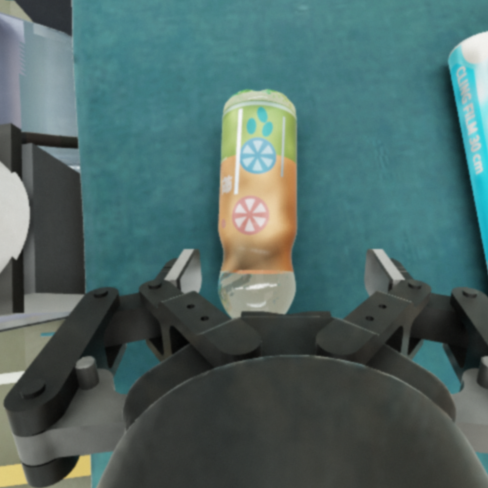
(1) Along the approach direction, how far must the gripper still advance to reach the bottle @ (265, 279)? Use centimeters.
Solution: approx. 4.6cm
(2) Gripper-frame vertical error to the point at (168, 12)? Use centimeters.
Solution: 17.0cm up
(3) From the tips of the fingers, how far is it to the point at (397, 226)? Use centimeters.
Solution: approx. 15.8cm
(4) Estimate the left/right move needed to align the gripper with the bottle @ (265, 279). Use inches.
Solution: 0.4in left
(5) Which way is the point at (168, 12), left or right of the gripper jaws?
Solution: left
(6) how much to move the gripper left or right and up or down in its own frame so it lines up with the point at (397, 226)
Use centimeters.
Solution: 10.2cm right, 2.0cm down
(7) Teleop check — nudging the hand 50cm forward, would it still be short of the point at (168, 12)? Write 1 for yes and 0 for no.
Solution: 0
